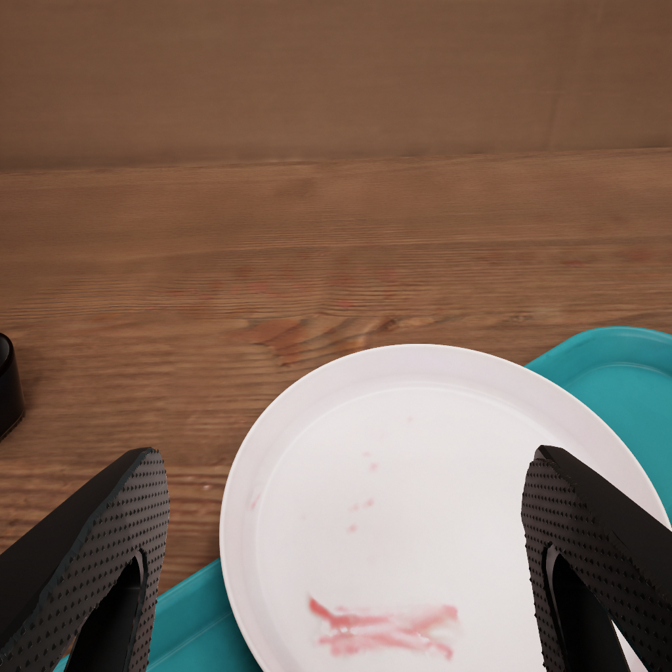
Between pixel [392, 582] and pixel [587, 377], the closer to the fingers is pixel [392, 582].
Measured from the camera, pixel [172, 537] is 28.9 centimetres away.
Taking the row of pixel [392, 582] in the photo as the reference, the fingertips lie above it.
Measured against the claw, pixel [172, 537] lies left.
